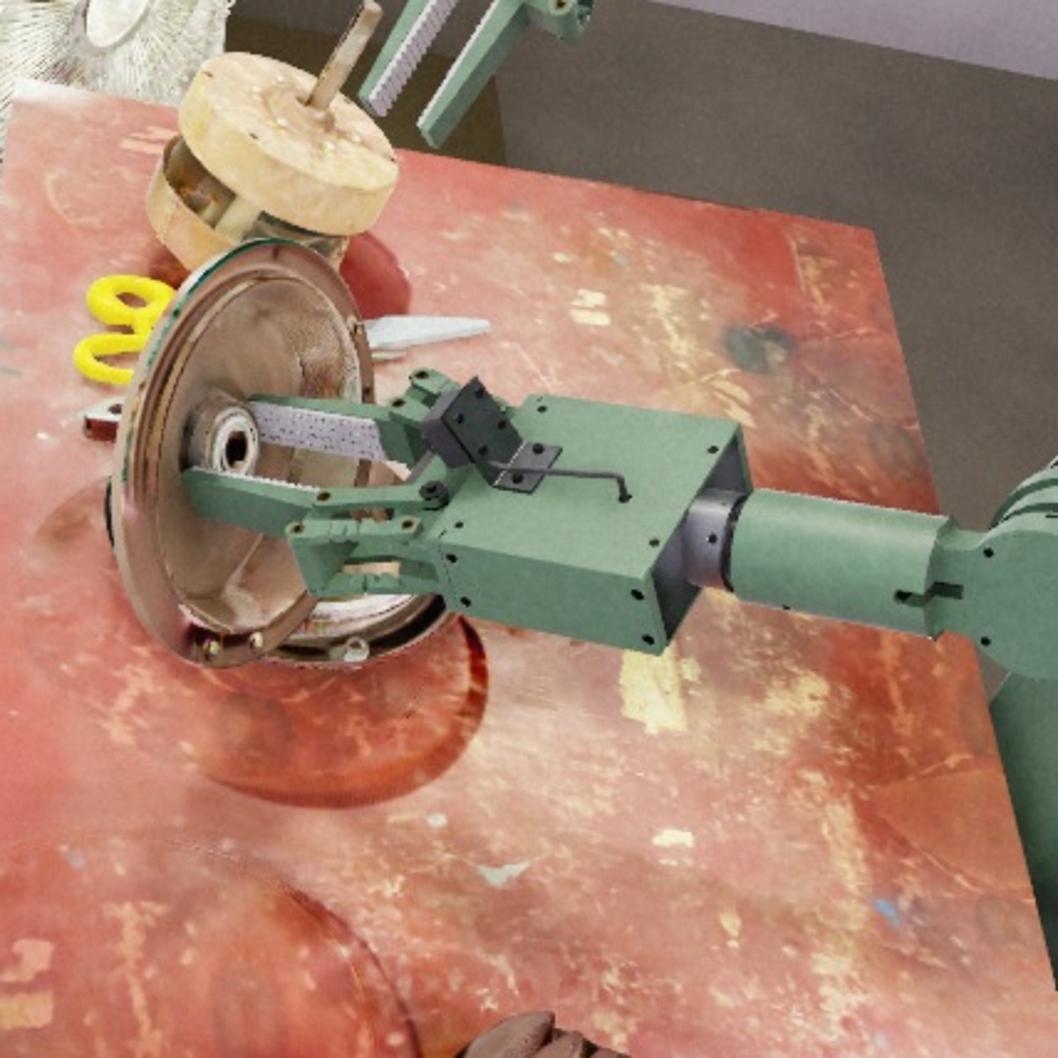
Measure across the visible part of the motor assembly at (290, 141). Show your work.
Physical size ≈ 13.4 cm
Edge pixels: (161, 156), (381, 131)
Size in the image = √((381 − 161)² + (156 − 131)²) = 221 px
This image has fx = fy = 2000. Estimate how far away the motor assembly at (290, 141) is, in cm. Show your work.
Distance = focal length × physical size / size in the image = 2000 × 13.4 / 221 = 121.3 cm
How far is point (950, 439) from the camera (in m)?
2.554
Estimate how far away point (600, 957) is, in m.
0.902
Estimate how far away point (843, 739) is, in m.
1.043
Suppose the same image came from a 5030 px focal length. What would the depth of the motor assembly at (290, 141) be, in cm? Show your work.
Distance = focal length × physical size / size in the image = 5030 × 13.4 / 221 = 305.0 cm
